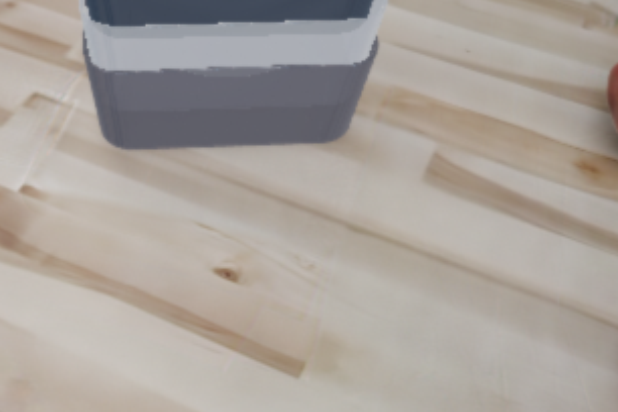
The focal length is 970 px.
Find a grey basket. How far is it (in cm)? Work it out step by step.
Pixel: (160, 120)
Edge pixels: (91, 89), (361, 93)
Apparent size = sqrt((361 - 91)**2 + (93 - 89)**2) = 270 px
True size ~ 18.0 cm
Depth = focal length * true size / apparent size = 970 * 18.0 / 270 = 64.7 cm
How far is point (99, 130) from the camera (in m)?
0.699
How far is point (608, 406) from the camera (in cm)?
54.7
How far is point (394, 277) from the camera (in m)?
0.609
